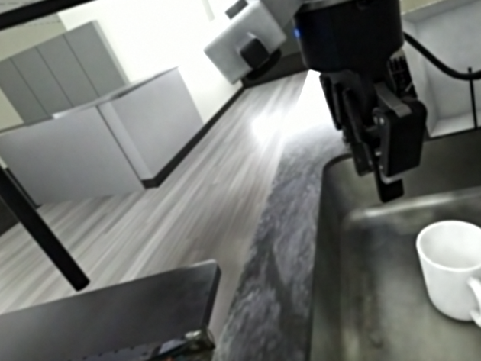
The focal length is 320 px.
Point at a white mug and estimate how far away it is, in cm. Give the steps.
Location: (460, 291)
Endpoints: (456, 221), (456, 319)
Apparent size = 319 - 221 = 98 px
Physical size ≈ 11.4 cm
Depth = focal length × physical size / apparent size = 320 × 11.4 / 98 = 37.2 cm
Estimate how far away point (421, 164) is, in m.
0.53
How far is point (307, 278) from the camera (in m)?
0.33
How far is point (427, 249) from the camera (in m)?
0.42
